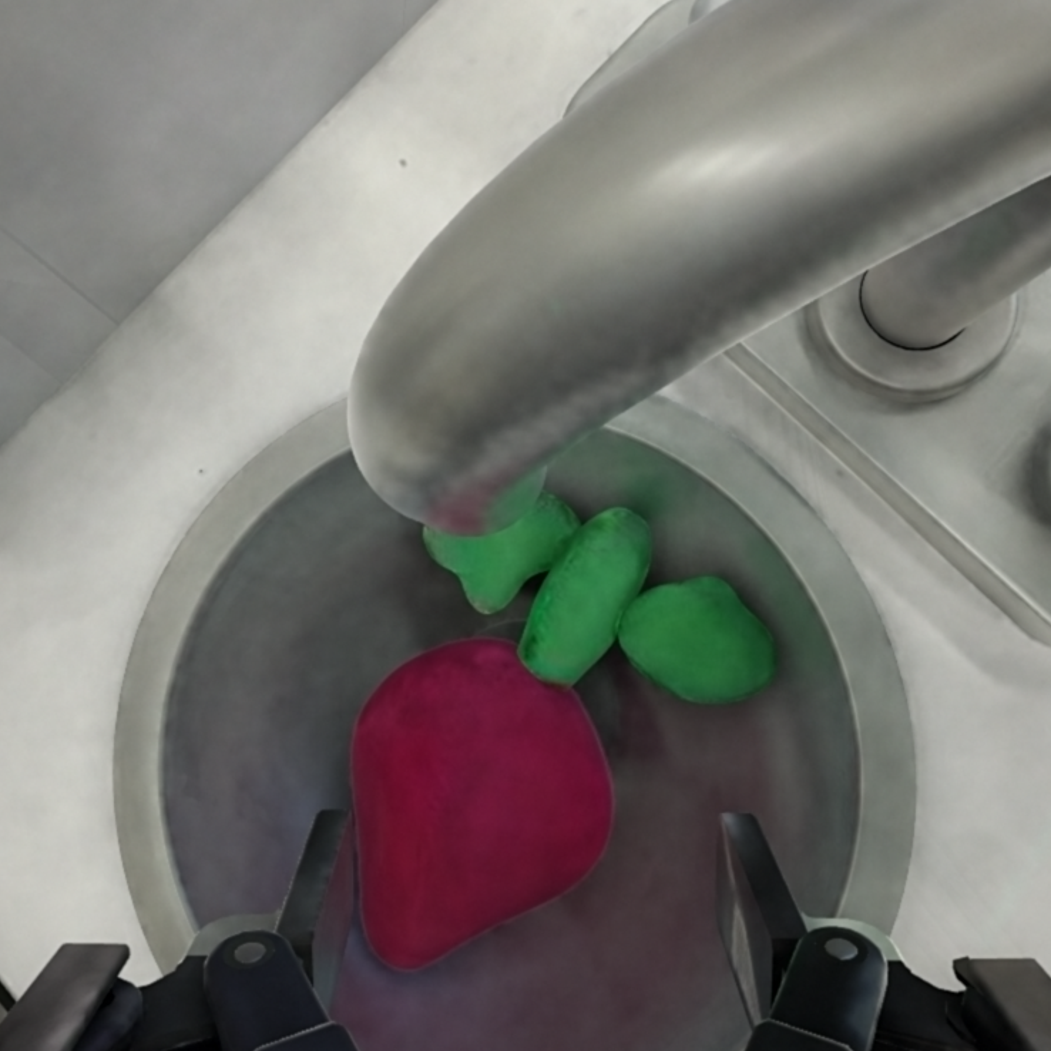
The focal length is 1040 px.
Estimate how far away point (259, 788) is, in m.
0.250
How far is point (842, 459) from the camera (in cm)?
21.3
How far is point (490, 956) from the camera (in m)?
0.250
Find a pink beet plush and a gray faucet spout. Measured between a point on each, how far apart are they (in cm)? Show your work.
Pink beet plush: pixel (442, 826), depth ≈ 21.9 cm
Gray faucet spout: pixel (704, 170), depth ≈ 6.0 cm
Gap in the image plane ≈ 10.4 cm
Depth gap = 21.9 − 6.0 = 15.9 cm
Total distance = √(gap in the image plane² + depth gap²) = √(10.4² + 15.9²) = 19.0 cm
